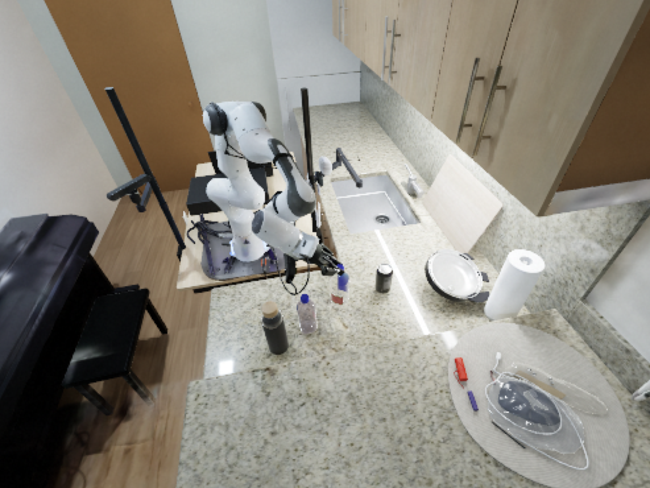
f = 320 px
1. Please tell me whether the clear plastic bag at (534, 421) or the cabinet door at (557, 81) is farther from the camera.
clear plastic bag
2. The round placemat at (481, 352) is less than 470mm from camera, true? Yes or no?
No.
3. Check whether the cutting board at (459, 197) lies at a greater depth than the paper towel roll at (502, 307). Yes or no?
Yes.
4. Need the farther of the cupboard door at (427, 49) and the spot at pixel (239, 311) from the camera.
spot at pixel (239, 311)
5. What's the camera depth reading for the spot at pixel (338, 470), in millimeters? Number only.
786
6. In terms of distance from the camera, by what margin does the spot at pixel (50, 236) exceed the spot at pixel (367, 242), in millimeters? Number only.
346
